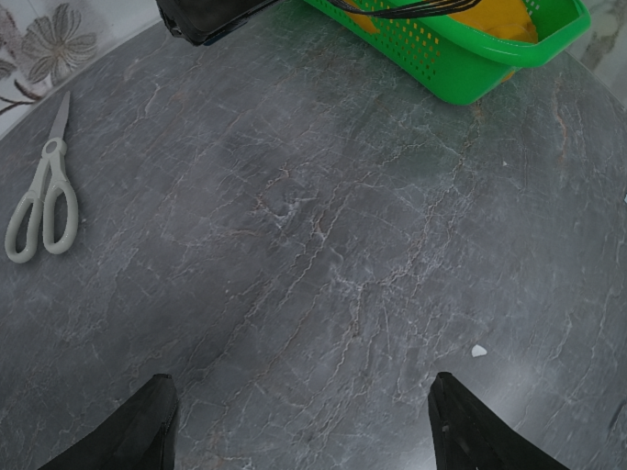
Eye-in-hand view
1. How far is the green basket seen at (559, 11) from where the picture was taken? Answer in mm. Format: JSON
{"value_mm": 265}
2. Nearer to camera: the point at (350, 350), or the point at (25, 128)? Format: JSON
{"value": "point at (350, 350)"}
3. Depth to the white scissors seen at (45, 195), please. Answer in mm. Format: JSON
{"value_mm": 248}
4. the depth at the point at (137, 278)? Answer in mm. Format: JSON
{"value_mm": 229}
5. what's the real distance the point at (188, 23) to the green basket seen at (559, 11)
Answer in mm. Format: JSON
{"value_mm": 403}
